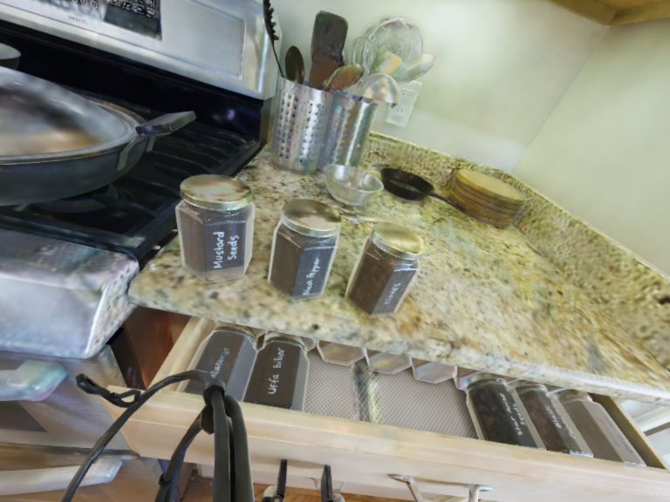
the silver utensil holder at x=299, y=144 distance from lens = 58.1 cm
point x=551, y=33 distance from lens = 64.0 cm
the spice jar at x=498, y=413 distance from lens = 35.7 cm
